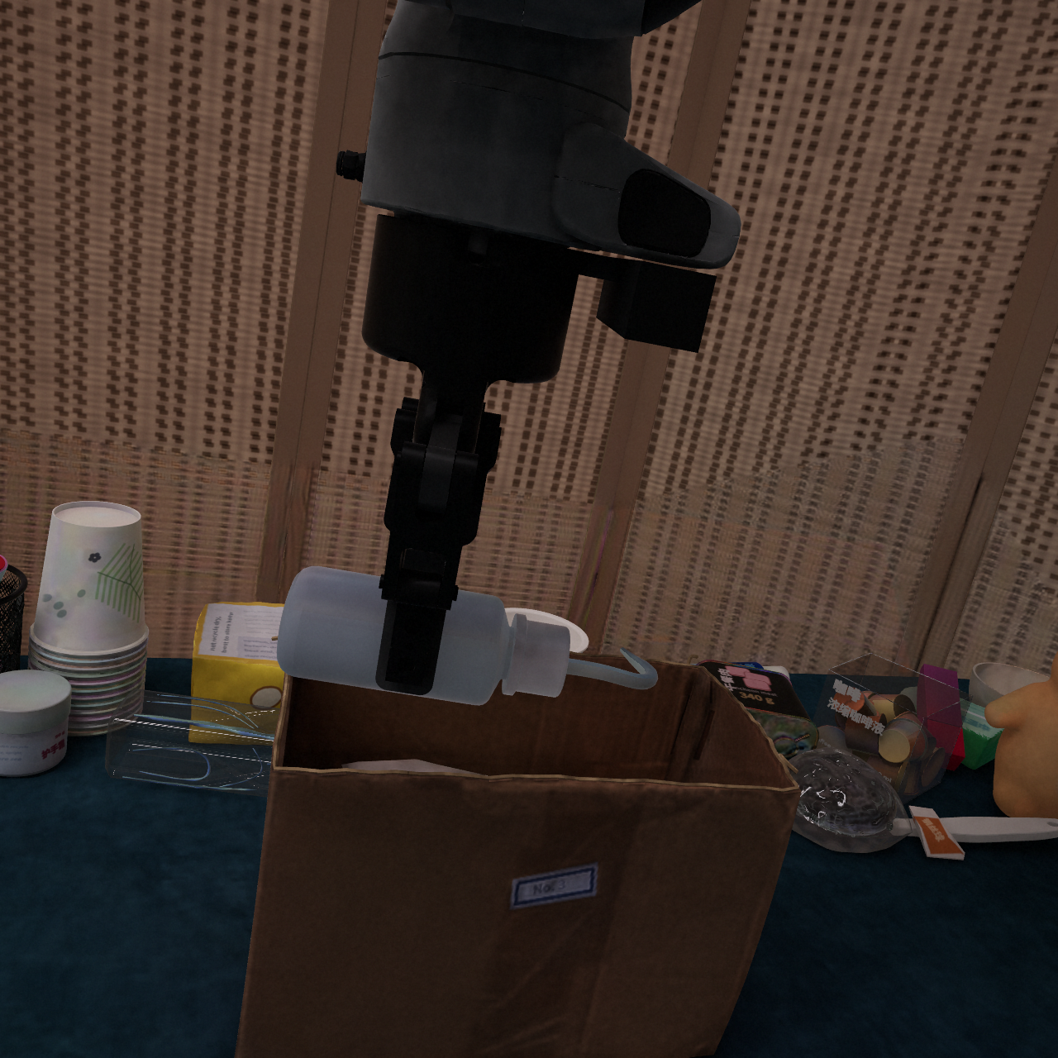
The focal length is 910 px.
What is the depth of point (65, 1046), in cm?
39.2
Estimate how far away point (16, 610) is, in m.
0.588
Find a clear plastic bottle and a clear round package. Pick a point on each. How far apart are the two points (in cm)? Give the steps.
Clear plastic bottle: pixel (227, 745), depth: about 56.2 cm
Clear round package: pixel (862, 797), depth: about 64.4 cm
Difference across the image: about 42.4 cm
Depth difference = 64.4 - 56.2 = 8.2 cm
Total distance = sqrt(difference across the image^2 + depth difference^2) = sqrt(42.4^2 + 8.2^2) = 43.2 cm
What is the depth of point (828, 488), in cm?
130.1
